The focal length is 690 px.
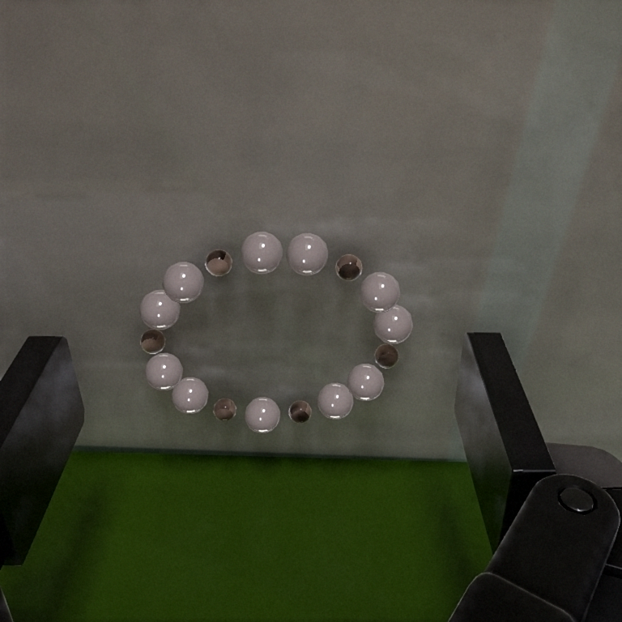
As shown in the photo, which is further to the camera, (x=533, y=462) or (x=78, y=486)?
(x=78, y=486)

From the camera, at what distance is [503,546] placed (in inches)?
3.46

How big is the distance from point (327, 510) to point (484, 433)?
0.06 metres

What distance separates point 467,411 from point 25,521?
0.265ft

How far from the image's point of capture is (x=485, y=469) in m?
0.12

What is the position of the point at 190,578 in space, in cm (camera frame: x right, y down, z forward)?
(-2.7, 5.9, 15.3)

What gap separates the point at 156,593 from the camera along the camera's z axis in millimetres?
150

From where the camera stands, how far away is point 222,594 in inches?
5.91

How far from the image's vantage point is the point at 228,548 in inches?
6.28

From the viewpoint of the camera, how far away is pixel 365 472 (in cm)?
18.0

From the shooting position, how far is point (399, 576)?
0.15 m

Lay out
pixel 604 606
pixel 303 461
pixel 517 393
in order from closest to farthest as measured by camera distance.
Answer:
pixel 604 606 → pixel 517 393 → pixel 303 461

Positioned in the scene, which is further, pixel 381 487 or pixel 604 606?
pixel 381 487

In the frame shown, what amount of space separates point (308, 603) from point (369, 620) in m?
0.01

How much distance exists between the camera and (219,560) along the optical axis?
0.16 meters

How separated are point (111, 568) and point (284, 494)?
4.4 cm

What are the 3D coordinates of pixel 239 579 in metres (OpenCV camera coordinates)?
(-0.016, 0.060, 0.153)

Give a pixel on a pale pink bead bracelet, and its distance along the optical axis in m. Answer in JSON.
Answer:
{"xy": [176, 290], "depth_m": 0.140}
